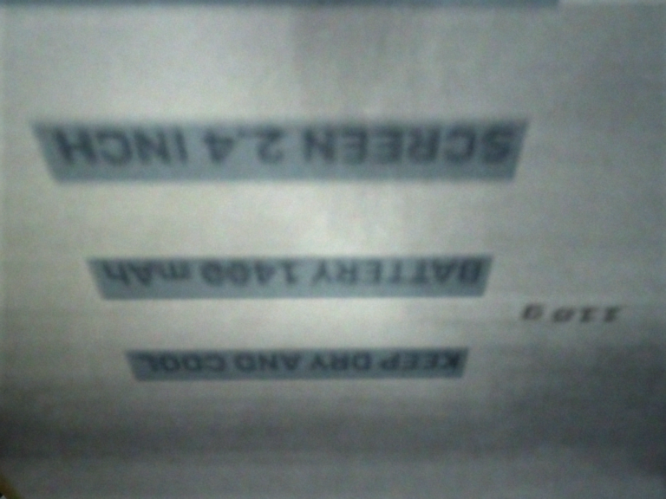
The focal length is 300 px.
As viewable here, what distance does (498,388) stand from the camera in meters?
0.030

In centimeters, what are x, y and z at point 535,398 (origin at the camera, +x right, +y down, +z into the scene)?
(2.1, 1.6, 3.1)

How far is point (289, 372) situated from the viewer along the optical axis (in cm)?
2.9

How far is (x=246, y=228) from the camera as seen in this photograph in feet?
0.074

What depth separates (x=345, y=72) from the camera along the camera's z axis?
0.018 m

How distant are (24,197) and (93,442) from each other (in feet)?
0.094

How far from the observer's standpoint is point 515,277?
2.5 centimetres

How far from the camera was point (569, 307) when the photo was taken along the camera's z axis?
1.03 inches

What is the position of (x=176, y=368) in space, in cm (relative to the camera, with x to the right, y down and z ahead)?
(-1.5, 1.1, 2.9)

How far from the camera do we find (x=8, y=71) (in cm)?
1.8

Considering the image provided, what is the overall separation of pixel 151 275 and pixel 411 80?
0.024m

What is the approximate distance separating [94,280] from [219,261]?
0.011 metres

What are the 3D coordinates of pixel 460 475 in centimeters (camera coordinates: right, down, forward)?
(1.6, 2.8, 3.7)

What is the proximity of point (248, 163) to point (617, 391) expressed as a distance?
42 mm

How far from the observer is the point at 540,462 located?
3.6 centimetres

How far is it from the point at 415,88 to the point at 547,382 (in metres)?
0.031

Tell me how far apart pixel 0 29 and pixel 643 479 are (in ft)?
0.244

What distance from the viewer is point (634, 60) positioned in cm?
1.8
